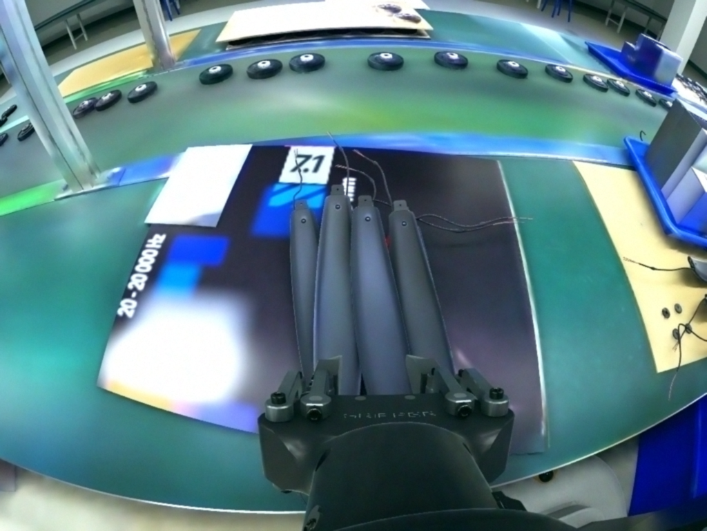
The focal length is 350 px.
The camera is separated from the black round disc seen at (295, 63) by 61.9 cm.
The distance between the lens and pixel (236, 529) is 76.7 cm.
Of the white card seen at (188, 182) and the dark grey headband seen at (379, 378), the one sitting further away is the white card.
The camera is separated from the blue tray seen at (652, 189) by 39.6 cm.
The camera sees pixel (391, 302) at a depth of 29.4 cm.
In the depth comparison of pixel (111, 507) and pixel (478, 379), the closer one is pixel (478, 379).
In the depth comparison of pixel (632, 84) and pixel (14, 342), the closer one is pixel (14, 342).
